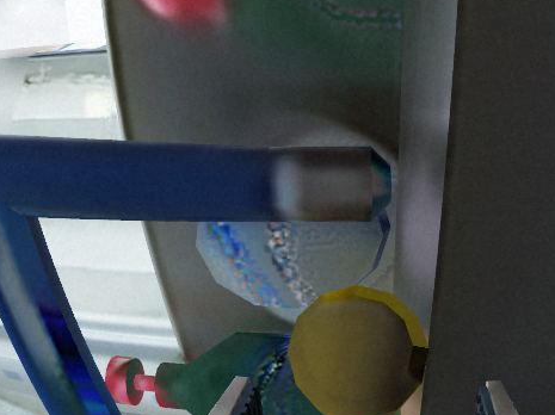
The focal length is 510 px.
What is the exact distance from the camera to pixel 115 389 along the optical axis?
0.939ft

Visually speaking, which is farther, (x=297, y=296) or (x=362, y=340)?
(x=297, y=296)

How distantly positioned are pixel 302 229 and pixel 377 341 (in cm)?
10.8

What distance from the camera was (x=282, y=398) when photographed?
0.25 meters

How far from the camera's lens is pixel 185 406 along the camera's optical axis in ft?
0.92

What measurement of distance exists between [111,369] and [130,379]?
1.3 cm

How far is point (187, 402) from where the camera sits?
0.908 feet

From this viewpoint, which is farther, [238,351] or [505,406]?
[238,351]

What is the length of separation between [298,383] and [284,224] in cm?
10.8

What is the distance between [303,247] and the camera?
245mm

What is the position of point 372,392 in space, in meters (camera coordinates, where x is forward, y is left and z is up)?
(0.129, -0.023, -0.050)

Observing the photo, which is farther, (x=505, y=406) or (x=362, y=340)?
(x=362, y=340)

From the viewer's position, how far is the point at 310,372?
0.440 feet

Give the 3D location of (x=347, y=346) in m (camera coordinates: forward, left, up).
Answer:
(0.136, -0.018, -0.038)

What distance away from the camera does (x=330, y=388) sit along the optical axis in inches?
5.17

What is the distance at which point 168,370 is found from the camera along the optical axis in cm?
28.9

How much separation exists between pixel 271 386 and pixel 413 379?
13.8 cm

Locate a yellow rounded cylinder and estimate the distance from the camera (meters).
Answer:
(377, 366), 0.132 meters
